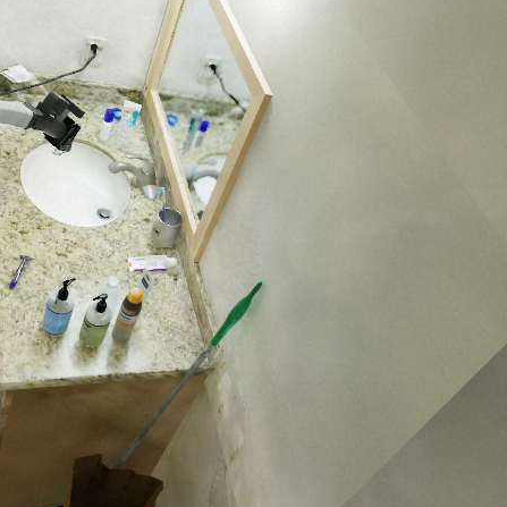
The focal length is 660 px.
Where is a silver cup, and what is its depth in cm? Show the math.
Position in the image: (168, 228)
Edges: (160, 245), (172, 208)
Size in pixels = sqrt((172 - 160)^2 + (245 - 208)^2) = 39 px
True size: about 12.2 cm
Distance from the camera = focal length * true size / size in pixels = 660 * 12.2 / 39 = 206.5 cm
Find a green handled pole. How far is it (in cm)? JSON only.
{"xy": [216, 339], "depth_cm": 169.9}
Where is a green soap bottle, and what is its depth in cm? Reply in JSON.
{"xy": [90, 328], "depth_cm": 167.5}
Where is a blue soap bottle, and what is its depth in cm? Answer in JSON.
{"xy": [53, 321], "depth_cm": 167.0}
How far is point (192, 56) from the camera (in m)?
2.100
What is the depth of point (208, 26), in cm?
199.0
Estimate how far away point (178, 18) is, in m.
2.232
